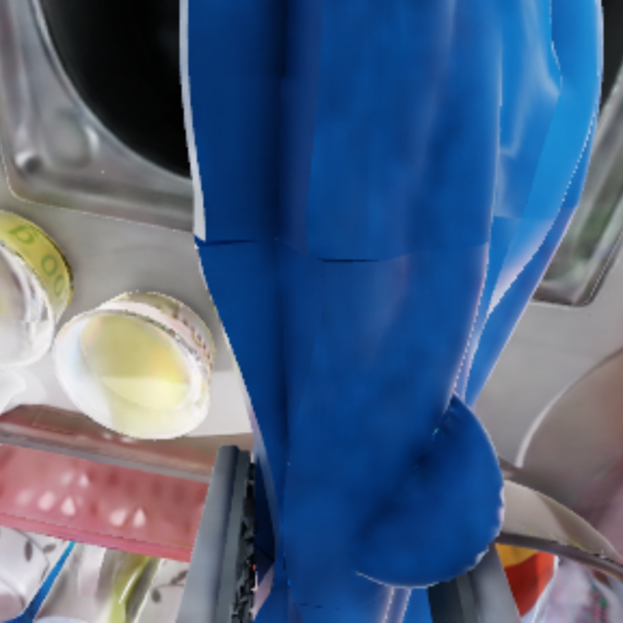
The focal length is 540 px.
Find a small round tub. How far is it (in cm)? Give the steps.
Location: (148, 355)
Edge pixels: (54, 365), (211, 365)
Span in the image = 211 - 54 = 157 px
Real span ≈ 11.3 cm
Depth = focal length * real span / span in the image = 540 * 11.3 / 157 = 38.9 cm
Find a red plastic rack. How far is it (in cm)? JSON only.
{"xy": [76, 502], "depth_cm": 38.3}
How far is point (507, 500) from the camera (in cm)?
36.9
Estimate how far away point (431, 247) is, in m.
0.077
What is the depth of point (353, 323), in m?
0.075
